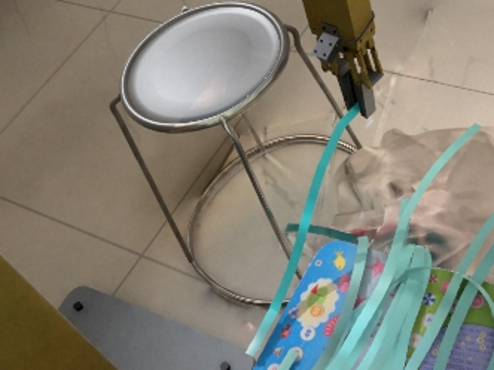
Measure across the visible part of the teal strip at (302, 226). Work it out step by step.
True size: about 36.6 cm
Edge pixels: (251, 355), (350, 110)
Size in the image = sqrt((350 - 251)^2 + (355 - 110)^2) = 264 px
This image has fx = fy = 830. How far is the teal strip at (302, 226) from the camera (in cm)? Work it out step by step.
Distance = focal length * true size / size in the image = 830 * 36.6 / 264 = 115.1 cm
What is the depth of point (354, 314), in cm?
113.0
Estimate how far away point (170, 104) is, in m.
1.271
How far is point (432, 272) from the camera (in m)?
1.143
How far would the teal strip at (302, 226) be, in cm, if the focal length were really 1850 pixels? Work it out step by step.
Distance = focal length * true size / size in the image = 1850 * 36.6 / 264 = 256.5 cm
